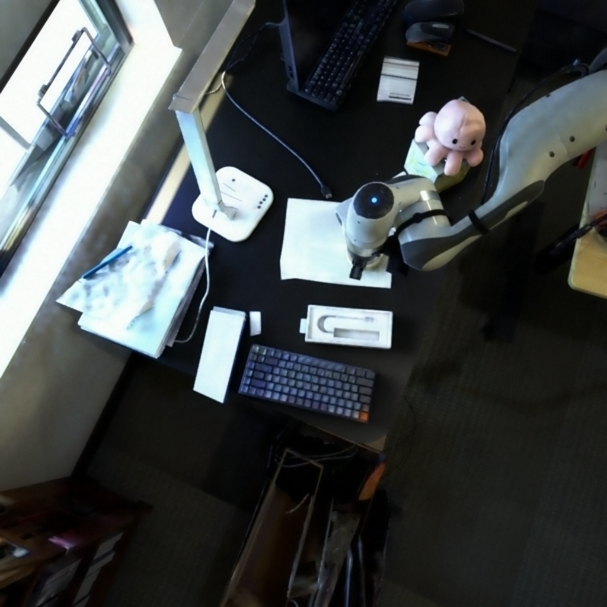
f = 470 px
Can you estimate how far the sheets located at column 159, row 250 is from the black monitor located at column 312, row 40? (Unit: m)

0.64

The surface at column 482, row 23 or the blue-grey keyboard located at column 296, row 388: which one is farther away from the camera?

surface at column 482, row 23

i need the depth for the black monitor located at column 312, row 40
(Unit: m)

1.15

